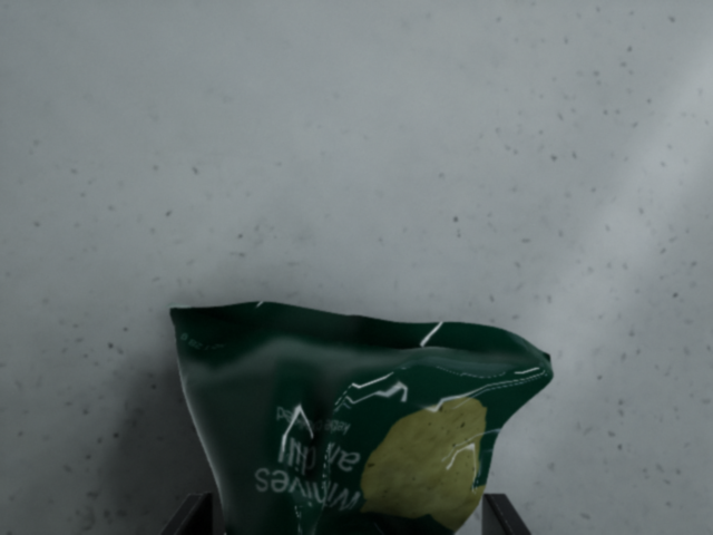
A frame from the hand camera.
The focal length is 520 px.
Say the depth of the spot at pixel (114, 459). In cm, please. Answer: About 20.4 centimetres
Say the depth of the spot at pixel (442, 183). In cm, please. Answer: About 22.4 centimetres
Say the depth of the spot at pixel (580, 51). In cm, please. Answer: About 23.5 centimetres
